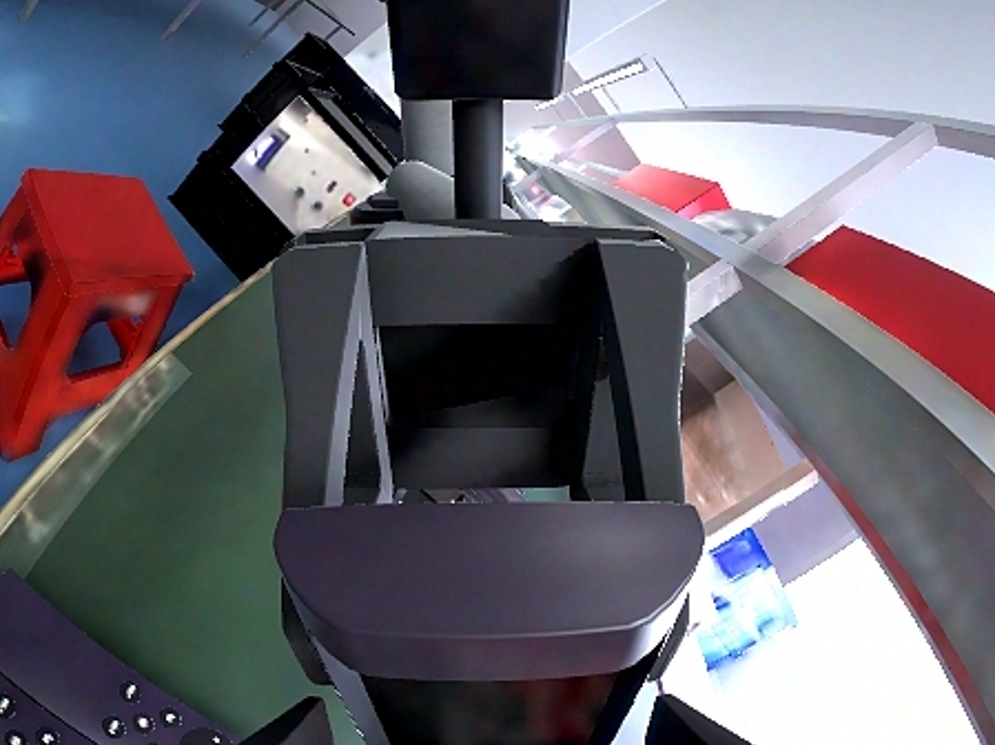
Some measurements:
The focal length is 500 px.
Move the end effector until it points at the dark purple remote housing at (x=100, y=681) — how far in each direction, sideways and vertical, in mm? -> left: 169 millimetres, then down: 72 millimetres
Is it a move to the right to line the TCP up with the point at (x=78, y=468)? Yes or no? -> no
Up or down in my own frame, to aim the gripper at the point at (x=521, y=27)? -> up
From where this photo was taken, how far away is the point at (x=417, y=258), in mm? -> 102 millimetres
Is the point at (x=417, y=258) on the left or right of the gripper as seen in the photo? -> left
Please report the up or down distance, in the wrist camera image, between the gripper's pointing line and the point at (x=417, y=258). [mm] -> up: 87 millimetres
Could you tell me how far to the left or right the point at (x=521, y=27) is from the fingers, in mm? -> right: 7 millimetres
